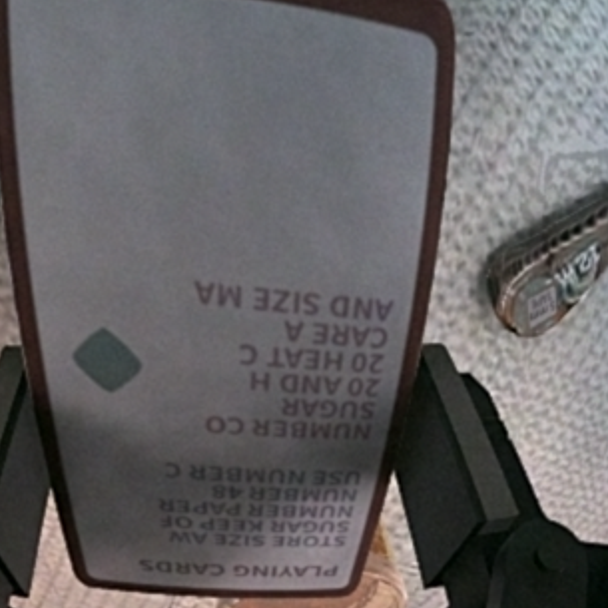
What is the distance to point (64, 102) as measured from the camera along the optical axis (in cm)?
5.6

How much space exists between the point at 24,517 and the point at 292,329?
4.8 centimetres

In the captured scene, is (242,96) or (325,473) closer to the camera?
(242,96)

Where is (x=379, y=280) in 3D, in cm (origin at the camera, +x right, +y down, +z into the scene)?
(1.0, -0.3, 7.4)

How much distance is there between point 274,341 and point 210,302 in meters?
0.011

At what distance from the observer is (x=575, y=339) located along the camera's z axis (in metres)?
0.233

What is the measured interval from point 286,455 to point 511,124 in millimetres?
155

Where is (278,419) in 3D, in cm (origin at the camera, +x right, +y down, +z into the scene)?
(-0.4, 1.8, 8.2)

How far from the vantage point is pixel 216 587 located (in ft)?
0.327

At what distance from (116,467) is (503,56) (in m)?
0.179

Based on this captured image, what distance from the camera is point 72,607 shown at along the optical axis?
11.03 inches

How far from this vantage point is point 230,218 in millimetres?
66

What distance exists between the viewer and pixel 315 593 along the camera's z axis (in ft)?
0.347

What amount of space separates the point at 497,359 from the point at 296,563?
0.520 feet

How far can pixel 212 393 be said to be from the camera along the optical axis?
3.05 inches

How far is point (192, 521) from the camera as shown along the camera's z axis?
8.9cm

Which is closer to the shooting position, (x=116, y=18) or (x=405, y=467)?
(x=116, y=18)

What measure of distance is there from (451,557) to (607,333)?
0.678 ft

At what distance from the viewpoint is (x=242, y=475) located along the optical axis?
0.282 feet

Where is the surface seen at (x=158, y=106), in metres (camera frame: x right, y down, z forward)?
(-0.016, -0.023, 0.059)

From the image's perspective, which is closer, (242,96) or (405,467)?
(242,96)
